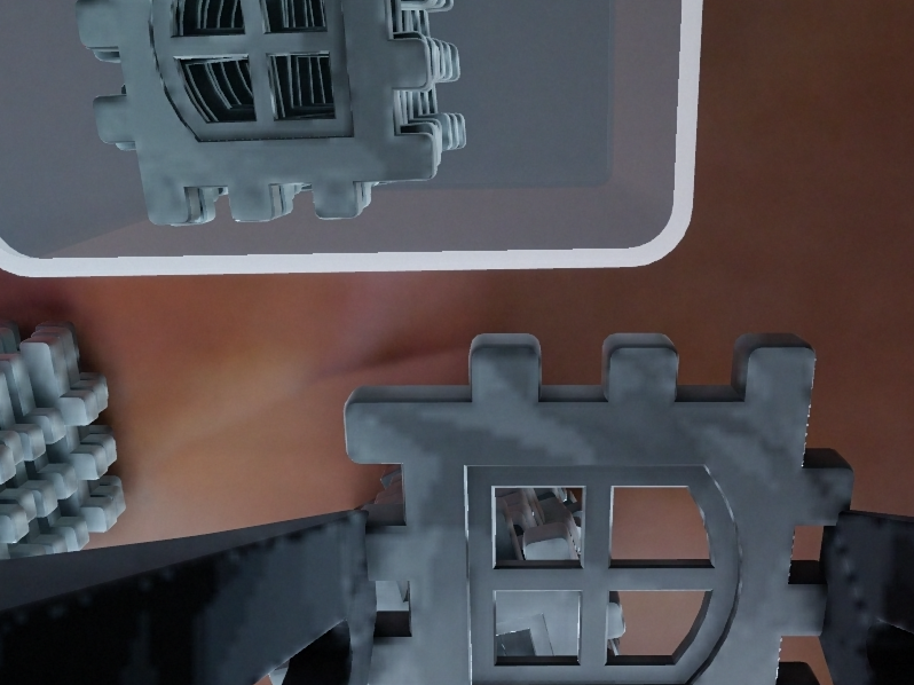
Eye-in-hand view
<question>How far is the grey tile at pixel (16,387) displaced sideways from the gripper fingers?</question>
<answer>left by 12.2 cm</answer>
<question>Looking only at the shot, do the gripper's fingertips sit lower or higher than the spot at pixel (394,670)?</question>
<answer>higher</answer>
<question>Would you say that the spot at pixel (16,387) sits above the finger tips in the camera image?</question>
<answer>yes</answer>
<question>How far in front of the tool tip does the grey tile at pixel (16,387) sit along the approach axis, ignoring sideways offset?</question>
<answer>9.7 cm</answer>
